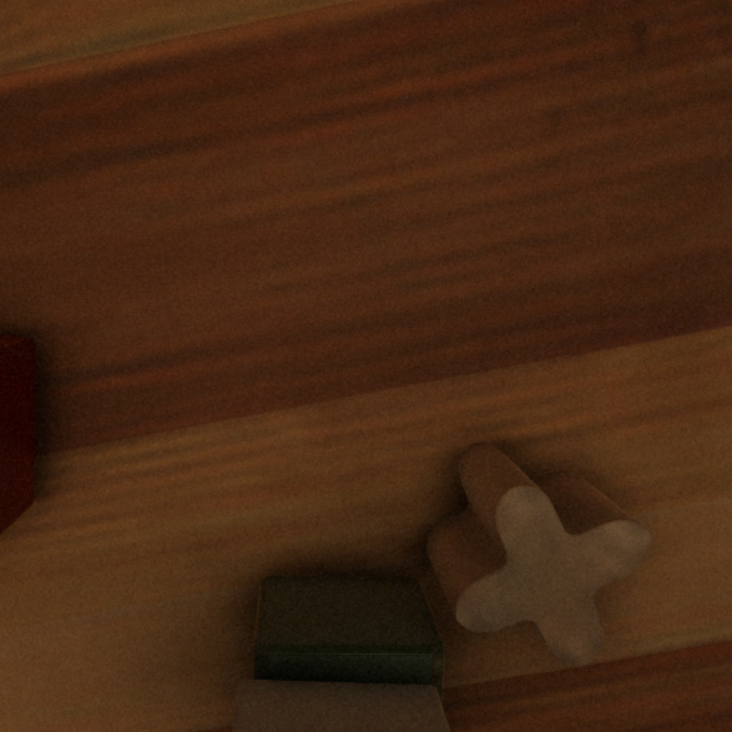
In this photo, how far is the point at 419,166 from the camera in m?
0.14

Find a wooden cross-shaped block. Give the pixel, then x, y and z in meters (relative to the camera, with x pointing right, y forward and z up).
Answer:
(504,550), at (0.020, 0.120, -0.028)

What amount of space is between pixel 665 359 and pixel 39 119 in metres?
0.11

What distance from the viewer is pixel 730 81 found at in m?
0.14

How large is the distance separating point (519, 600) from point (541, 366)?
43 millimetres

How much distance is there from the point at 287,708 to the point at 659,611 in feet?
0.26

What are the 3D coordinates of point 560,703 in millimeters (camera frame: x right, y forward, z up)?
(38, 155, -66)

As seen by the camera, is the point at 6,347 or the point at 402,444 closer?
the point at 6,347

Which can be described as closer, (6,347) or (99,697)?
(6,347)

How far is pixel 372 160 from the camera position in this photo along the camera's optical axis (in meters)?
0.14

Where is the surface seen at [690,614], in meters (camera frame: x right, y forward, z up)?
(0.061, 0.154, -0.047)

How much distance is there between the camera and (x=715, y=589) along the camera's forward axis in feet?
0.51

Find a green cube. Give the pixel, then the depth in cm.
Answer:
(382, 621), 12.8 cm

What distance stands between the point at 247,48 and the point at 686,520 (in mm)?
112

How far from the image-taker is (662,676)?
0.16 meters

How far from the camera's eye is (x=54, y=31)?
0.428 feet

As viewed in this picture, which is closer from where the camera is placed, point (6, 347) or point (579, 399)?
point (6, 347)

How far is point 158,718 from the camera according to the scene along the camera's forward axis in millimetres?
148

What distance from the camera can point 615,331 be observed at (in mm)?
145
